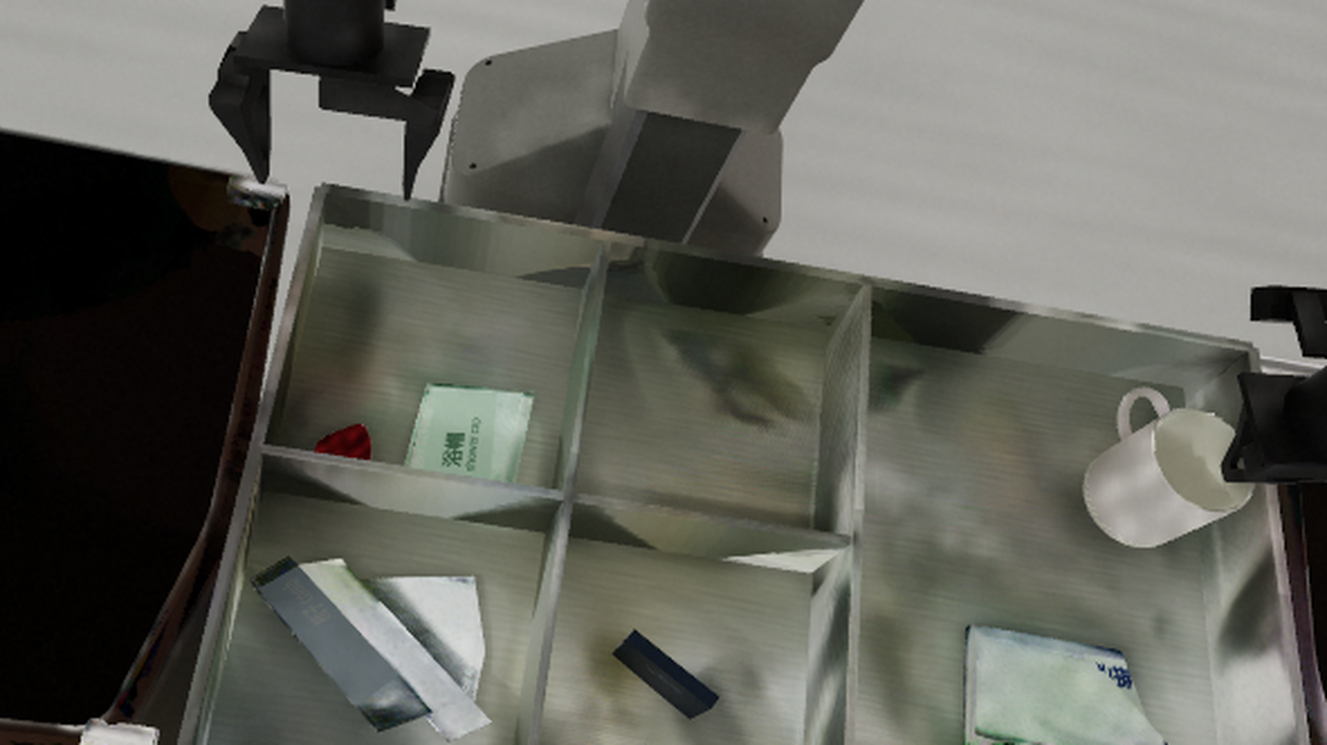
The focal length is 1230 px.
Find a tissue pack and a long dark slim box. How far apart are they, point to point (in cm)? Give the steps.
Tissue pack: pixel (1038, 685), depth: about 89.9 cm
Long dark slim box: pixel (331, 636), depth: about 84.1 cm
Difference in the image plane: about 50.7 cm
Depth difference = 89.9 - 84.1 = 5.8 cm
Total distance = sqrt(difference in the image plane^2 + depth difference^2) = sqrt(50.7^2 + 5.8^2) = 51.0 cm
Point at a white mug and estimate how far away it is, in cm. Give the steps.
Location: (1137, 476)
Edge pixels: (1136, 547), (1204, 411)
Size in pixels = sqrt((1204 - 1136)^2 + (547 - 411)^2) = 152 px
Actual size: about 11.5 cm
Distance from the camera = focal length * actual size / size in pixels = 1230 * 11.5 / 152 = 93.1 cm
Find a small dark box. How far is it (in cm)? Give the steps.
Location: (692, 698)
Edge pixels: (621, 641), (708, 711)
Size in pixels = sqrt((708 - 621)^2 + (711 - 641)^2) = 112 px
Actual size: about 7.5 cm
Distance from the camera = focal length * actual size / size in pixels = 1230 * 7.5 / 112 = 82.4 cm
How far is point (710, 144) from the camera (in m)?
1.340
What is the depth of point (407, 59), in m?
0.711
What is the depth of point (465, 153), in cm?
173.2
